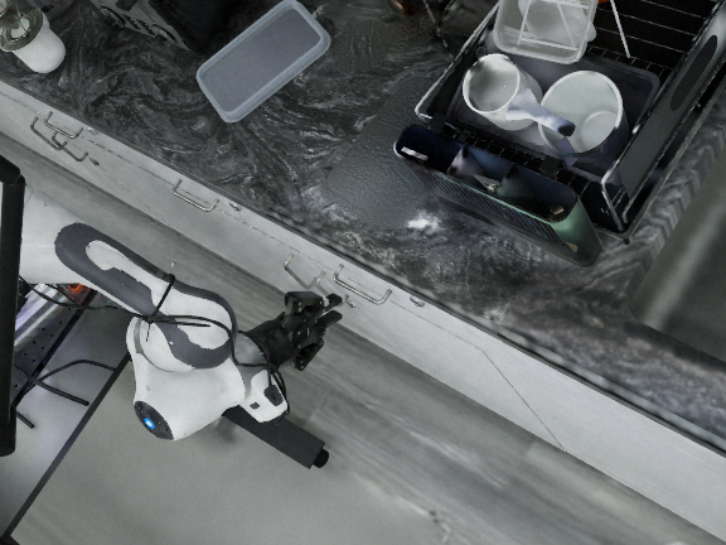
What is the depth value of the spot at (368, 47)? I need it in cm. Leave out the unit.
167
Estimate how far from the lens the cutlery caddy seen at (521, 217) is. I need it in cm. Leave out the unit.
127
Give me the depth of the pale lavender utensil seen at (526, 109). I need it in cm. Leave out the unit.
128
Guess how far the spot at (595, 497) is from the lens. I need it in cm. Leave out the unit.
210
